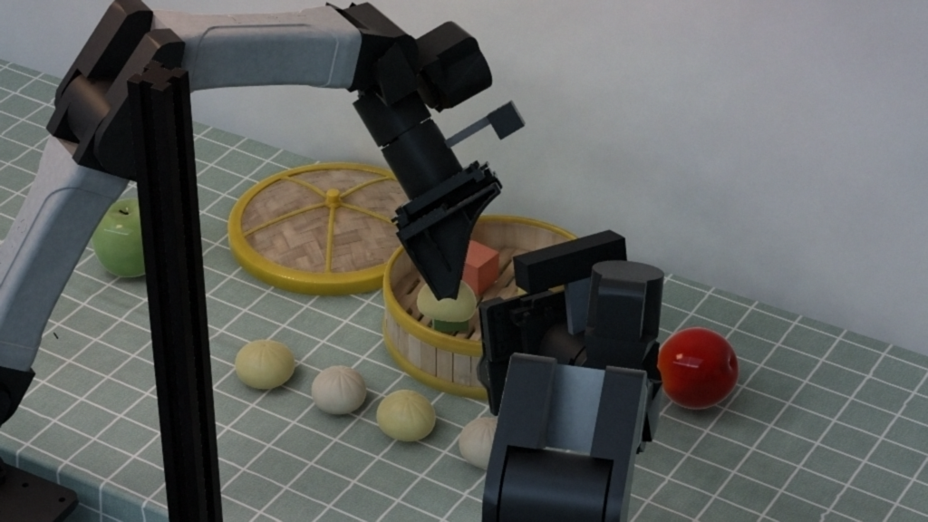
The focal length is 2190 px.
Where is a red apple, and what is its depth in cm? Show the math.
Pixel: (713, 371)
Endpoints: (689, 328), (708, 407)
Apparent size = √((708 − 689)² + (407 − 328)²) = 81 px
Real size ≈ 7.6 cm
Distance from the camera = focal length × real size / apparent size = 2190 × 7.6 / 81 = 205.5 cm
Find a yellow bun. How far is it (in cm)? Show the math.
Pixel: (450, 312)
Endpoints: (416, 300), (476, 300)
Apparent size = 476 − 416 = 60 px
Real size ≈ 5.4 cm
Distance from the camera = focal length × real size / apparent size = 2190 × 5.4 / 60 = 197.1 cm
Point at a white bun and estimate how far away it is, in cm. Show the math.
Pixel: (346, 387)
Endpoints: (311, 389), (365, 389)
Apparent size = 365 − 311 = 54 px
Real size ≈ 5.1 cm
Distance from the camera = focal length × real size / apparent size = 2190 × 5.1 / 54 = 206.8 cm
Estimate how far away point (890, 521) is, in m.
1.937
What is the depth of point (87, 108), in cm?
180.3
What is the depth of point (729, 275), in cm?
220.3
